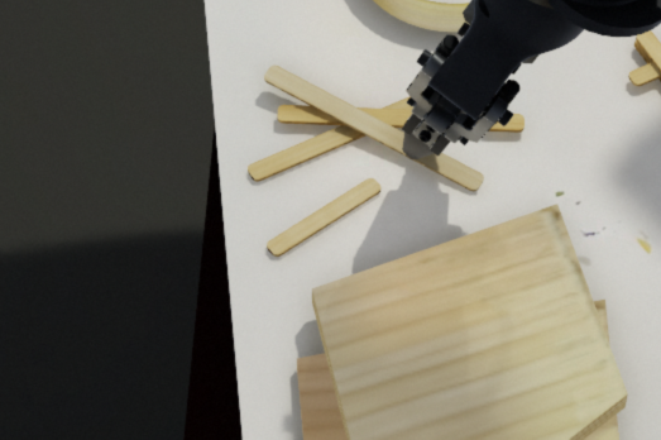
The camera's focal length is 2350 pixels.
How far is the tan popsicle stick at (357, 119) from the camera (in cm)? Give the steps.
Real size ≈ 11.3 cm
Edges: (266, 71), (481, 185)
Size in the image = √((481 - 266)² + (185 - 71)²) = 243 px
Distance from the camera = focal length × real size / size in the image = 2350 × 11.3 / 243 = 109.3 cm
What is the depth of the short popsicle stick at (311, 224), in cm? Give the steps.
Real size ≈ 6.0 cm
Edges: (269, 251), (377, 183)
Size in the image = √((377 - 269)² + (251 - 183)²) = 128 px
Distance from the camera = focal length × real size / size in the image = 2350 × 6.0 / 128 = 110.2 cm
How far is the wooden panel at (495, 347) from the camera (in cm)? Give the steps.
Real size ≈ 11.8 cm
Edges: (337, 402), (597, 312)
Size in the image = √((597 - 337)² + (402 - 312)²) = 275 px
Distance from the camera = focal length × real size / size in the image = 2350 × 11.8 / 275 = 100.8 cm
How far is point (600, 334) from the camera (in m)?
0.989
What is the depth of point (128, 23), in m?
2.012
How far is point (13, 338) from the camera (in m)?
1.813
